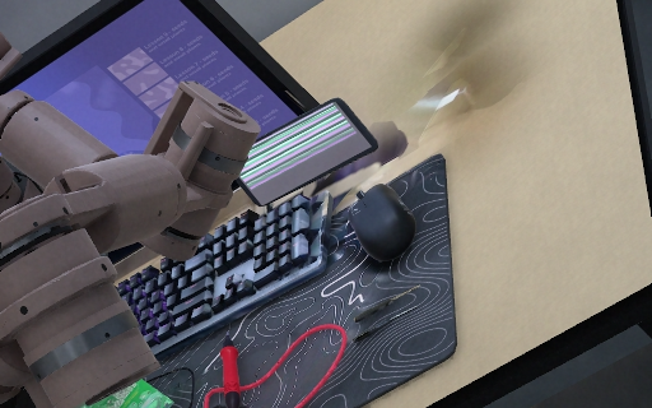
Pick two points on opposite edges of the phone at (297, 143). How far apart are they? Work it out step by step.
True size ≈ 7.0 cm
Edge pixels: (287, 122), (316, 180)
Size in the image = √((316 - 287)² + (180 - 122)²) = 65 px
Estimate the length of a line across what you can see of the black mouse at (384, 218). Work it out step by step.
True size ≈ 6.1 cm
Edge pixels: (357, 240), (403, 204)
Size in the image = √((403 - 357)² + (240 - 204)²) = 58 px
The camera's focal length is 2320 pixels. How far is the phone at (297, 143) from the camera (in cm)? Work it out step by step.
Distance = focal length × true size / size in the image = 2320 × 7.0 / 65 = 249.8 cm
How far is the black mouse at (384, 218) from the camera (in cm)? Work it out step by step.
Distance = focal length × true size / size in the image = 2320 × 6.1 / 58 = 244.0 cm
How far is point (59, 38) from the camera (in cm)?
247.3
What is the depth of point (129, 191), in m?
1.867
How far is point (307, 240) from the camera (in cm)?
246.2
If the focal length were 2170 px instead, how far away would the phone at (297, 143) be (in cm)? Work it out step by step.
Distance = focal length × true size / size in the image = 2170 × 7.0 / 65 = 233.7 cm
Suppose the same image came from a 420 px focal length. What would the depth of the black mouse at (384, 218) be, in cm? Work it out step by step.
Distance = focal length × true size / size in the image = 420 × 6.1 / 58 = 44.2 cm
